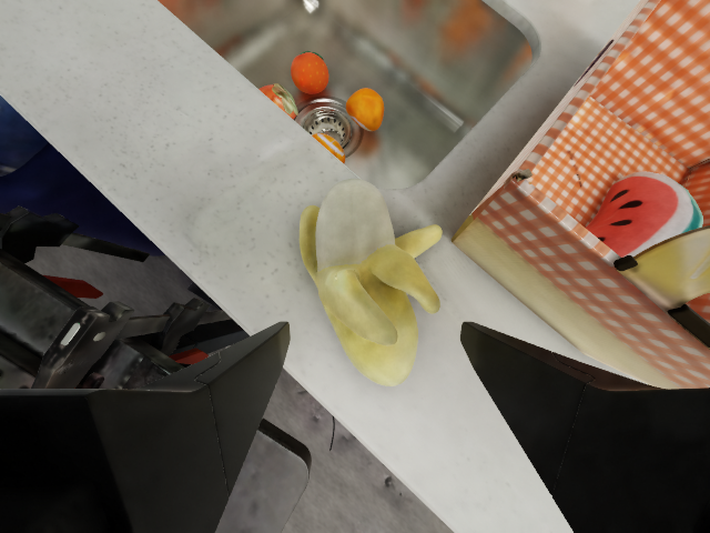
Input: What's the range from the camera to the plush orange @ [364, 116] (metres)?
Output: ~0.320 m.
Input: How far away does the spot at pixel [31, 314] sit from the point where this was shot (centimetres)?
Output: ~19.5 cm.
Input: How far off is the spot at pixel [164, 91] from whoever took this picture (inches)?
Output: ~7.4 in.
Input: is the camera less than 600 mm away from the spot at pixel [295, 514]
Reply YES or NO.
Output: NO.
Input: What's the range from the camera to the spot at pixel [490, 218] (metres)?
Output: ~0.116 m.
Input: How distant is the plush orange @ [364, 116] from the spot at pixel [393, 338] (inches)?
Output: ~13.2 in.
